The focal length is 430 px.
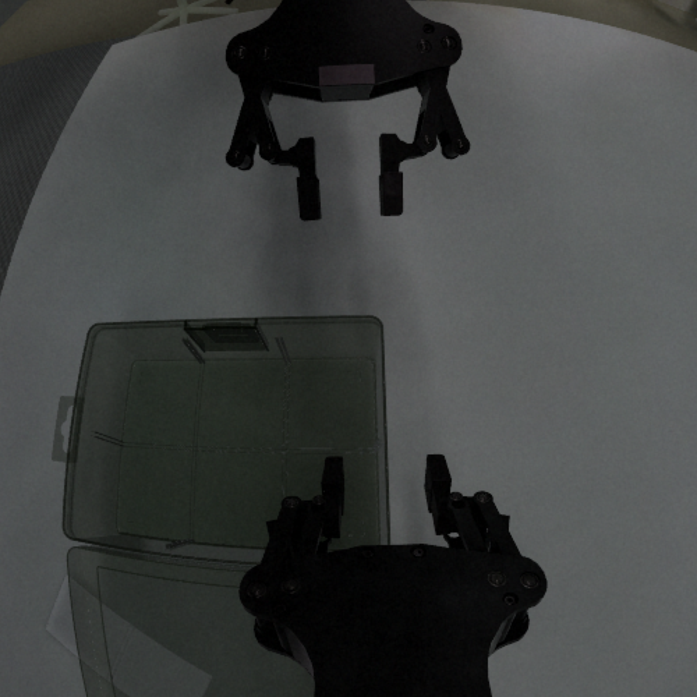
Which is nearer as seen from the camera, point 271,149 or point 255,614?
point 255,614

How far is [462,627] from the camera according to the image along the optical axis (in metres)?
0.095

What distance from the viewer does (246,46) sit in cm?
13.3

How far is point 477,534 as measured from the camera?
0.130 m

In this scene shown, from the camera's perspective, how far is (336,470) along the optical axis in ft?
0.543

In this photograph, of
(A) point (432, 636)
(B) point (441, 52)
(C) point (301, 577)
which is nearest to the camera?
(A) point (432, 636)

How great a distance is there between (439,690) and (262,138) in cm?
18.2

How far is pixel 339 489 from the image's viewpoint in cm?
16.0

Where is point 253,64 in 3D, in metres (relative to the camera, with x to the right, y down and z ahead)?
(-0.038, -0.105, 0.135)

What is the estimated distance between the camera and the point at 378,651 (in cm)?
9.0

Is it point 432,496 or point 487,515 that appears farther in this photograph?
point 432,496

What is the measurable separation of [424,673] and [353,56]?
19.5 centimetres

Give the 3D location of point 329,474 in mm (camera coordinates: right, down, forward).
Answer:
(-8, 49, 163)

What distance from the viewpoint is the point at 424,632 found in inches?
3.74

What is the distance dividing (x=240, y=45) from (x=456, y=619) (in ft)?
0.666

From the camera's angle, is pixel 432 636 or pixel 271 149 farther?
pixel 271 149

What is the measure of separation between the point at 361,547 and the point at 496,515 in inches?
1.96

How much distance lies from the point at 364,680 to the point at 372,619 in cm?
1.9

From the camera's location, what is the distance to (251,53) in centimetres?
13.4

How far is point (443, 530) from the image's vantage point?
148 millimetres

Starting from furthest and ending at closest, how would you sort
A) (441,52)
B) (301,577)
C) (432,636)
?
(441,52), (301,577), (432,636)

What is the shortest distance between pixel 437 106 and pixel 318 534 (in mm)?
160

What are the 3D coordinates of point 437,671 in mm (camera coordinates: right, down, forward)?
(20, 79, 84)
